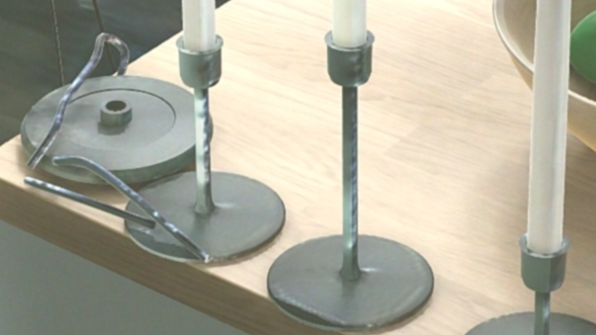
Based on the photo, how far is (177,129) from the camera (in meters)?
2.348

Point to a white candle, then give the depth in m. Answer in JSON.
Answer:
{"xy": [343, 19], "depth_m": 2.081}

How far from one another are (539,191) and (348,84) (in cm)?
15.8

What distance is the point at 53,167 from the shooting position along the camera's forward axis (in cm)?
231.7

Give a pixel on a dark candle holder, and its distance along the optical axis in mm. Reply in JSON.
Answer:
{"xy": [380, 284], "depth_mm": 2194}

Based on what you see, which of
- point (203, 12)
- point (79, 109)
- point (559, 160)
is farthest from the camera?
point (79, 109)

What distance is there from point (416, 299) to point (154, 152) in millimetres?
258

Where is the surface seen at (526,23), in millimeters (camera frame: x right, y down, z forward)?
(171, -108, 2334)

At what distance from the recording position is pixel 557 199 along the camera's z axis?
204.1 cm

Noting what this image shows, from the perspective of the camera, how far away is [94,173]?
7.564 ft

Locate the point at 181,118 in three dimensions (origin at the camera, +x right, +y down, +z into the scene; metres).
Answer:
(-0.088, -0.037, 2.362)

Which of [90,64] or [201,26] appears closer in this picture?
[201,26]

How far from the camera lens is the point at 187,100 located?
2.387m

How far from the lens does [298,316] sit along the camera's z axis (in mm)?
2166

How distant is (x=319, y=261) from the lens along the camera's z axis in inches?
87.38

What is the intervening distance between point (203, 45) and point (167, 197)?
150 mm

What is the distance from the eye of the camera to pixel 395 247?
7.333 ft

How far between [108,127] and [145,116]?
3.3 cm

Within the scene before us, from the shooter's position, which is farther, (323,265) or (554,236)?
(323,265)
